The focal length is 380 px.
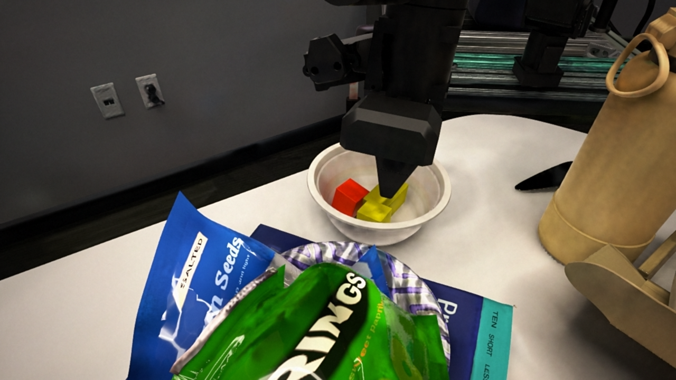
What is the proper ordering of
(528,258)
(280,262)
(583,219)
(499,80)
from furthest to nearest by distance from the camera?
(499,80)
(528,258)
(583,219)
(280,262)

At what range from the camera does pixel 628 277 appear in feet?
1.03

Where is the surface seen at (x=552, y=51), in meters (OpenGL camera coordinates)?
(0.331, 0.214, -0.581)

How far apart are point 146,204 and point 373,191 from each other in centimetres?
142.1

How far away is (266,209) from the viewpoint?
0.45 meters

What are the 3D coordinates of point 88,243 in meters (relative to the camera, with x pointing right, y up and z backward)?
(-0.936, -0.199, -1.412)

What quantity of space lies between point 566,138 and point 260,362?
587 mm

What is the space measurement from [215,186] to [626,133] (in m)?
1.57

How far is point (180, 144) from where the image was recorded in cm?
156.1

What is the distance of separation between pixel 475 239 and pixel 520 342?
121 mm

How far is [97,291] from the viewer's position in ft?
1.19

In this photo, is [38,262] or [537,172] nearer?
[537,172]

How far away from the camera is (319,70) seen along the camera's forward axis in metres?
0.28

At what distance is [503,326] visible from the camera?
0.29 metres

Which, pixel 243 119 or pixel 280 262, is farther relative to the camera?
pixel 243 119

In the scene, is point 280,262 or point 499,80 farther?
point 499,80

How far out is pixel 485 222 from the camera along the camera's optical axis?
44.2cm

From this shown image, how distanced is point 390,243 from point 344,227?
0.175 feet

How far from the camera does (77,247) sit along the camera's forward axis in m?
1.39

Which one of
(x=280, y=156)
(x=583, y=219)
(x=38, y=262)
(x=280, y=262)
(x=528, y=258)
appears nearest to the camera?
(x=280, y=262)

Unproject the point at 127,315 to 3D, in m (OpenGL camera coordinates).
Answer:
(-0.193, -0.115, -0.345)

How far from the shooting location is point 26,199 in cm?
134.9

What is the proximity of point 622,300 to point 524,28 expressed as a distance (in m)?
0.79
